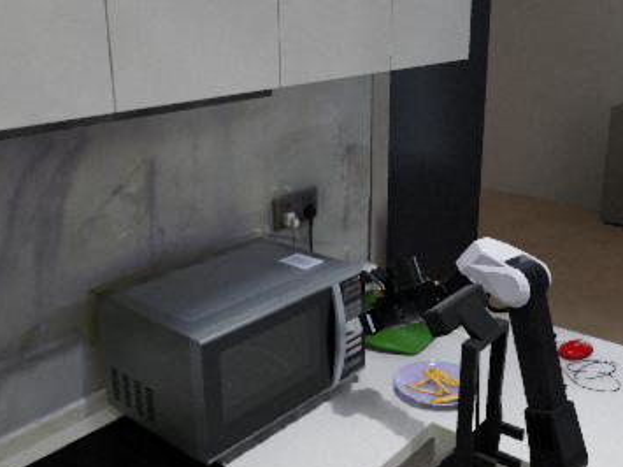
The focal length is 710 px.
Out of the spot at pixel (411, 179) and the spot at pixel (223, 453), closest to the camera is the spot at pixel (223, 453).
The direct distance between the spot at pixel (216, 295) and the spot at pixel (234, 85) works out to 0.4 m.
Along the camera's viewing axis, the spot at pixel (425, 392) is 1.6 m out.
